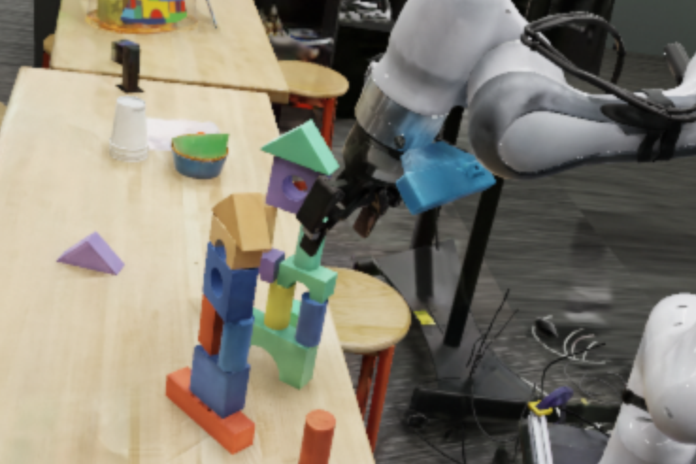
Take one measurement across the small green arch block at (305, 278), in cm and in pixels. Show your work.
True size ≈ 8.3 cm
Endpoints: (279, 268), (333, 289)
Size in pixels = √((333 − 279)² + (289 − 268)²) = 58 px
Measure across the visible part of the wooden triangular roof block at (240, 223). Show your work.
True size ≈ 7.1 cm
Endpoints: (235, 192), (245, 250)
Size in pixels = √((245 − 235)² + (250 − 192)²) = 59 px
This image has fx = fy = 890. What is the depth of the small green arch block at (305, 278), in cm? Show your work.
Distance = focal length × true size ÷ size in pixels = 890 × 8.3 ÷ 58 = 127.4 cm
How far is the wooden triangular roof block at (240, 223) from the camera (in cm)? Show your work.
Distance = focal length × true size ÷ size in pixels = 890 × 7.1 ÷ 59 = 107.1 cm
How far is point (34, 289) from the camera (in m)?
1.404
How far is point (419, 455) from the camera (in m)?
2.699
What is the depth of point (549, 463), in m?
1.428
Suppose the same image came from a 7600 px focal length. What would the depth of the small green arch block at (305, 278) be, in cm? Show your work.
Distance = focal length × true size ÷ size in pixels = 7600 × 8.3 ÷ 58 = 1087.6 cm
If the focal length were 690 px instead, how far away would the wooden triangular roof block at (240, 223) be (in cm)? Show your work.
Distance = focal length × true size ÷ size in pixels = 690 × 7.1 ÷ 59 = 83.0 cm
